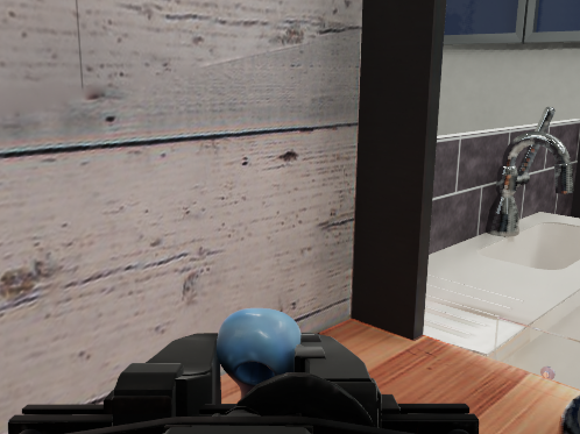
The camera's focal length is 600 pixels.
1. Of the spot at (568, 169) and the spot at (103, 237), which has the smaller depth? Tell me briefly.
That's the spot at (103, 237).
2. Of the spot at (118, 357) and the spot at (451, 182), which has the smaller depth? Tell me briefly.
That's the spot at (118, 357).
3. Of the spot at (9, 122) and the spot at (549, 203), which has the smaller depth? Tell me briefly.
That's the spot at (9, 122).
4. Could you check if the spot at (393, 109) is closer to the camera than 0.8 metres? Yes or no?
yes
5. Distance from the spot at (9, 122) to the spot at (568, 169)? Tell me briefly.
About 0.466 metres, straight-line.
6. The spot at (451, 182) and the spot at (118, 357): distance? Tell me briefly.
About 0.346 metres, straight-line.
